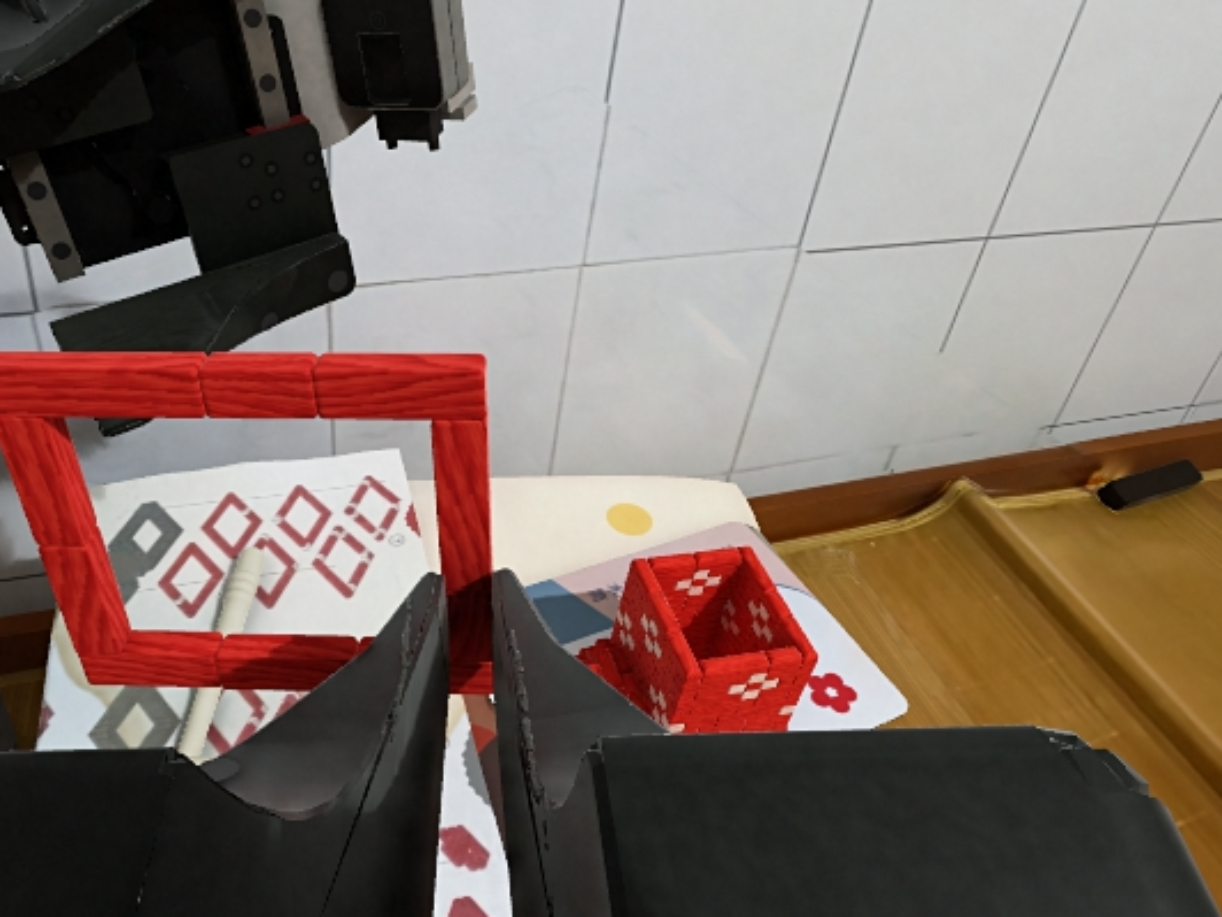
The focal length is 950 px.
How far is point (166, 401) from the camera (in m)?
0.131
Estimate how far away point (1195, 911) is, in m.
0.030
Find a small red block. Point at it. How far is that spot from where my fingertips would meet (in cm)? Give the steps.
Where the fingertips would meet: pixel (465, 563), depth ≈ 14.4 cm
Small red block: pixel (168, 667), depth ≈ 16.0 cm
Forward = object depth − fingertip depth = 16.0 − 14.4 = 1.6 cm
Right of the fingertips ≈ -5.1 cm
Down from the fingertips ≈ 2.0 cm
Straight-line distance = √(forward² + right² + down²) = √(1.6² + (-5.1)² + 2.0²) = 5.7 cm
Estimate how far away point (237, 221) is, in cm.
31.9
